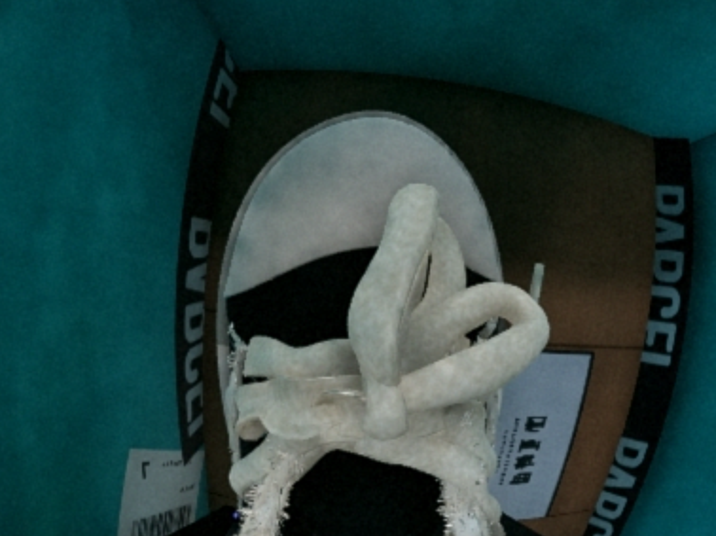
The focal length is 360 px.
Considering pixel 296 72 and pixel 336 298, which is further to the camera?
pixel 296 72

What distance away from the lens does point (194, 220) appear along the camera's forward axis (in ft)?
0.51

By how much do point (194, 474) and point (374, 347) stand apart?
0.17 m

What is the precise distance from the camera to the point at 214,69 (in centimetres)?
14.6

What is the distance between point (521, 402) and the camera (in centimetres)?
16.6

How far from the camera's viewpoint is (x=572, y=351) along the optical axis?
0.539 ft

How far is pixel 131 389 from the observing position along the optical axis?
0.11 metres

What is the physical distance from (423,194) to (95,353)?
4.23 inches

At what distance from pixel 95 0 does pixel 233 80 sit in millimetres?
112

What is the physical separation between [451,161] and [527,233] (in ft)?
0.31

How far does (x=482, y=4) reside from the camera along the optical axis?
105mm

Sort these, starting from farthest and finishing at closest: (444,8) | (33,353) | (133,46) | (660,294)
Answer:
(660,294), (444,8), (133,46), (33,353)

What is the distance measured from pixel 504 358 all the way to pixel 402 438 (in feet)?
0.08

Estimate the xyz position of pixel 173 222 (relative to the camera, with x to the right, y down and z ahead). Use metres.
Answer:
(-0.078, -0.020, 0.137)

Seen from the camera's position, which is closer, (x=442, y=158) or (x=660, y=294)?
(x=442, y=158)

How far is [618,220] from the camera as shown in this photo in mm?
165

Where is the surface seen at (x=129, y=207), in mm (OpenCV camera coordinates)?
(-79, -21, 105)

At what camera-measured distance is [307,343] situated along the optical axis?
8.4 cm

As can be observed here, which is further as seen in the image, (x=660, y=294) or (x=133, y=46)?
(x=660, y=294)

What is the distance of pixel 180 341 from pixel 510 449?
179 millimetres

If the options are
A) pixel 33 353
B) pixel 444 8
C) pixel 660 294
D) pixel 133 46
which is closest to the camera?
pixel 33 353

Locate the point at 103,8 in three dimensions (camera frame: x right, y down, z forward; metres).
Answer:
(-0.074, -0.075, 0.065)

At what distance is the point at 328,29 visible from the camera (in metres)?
0.14
